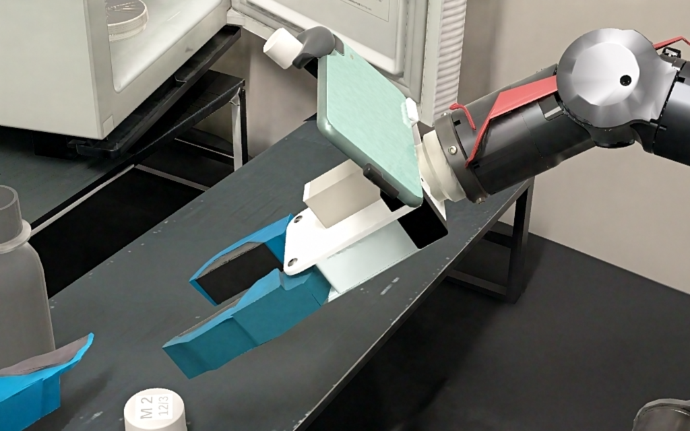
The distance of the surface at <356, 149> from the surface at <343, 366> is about 279 mm.
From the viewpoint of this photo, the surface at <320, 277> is 633 mm away.
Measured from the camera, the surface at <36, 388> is 665 mm away.
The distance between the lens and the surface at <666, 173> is 1068 mm.
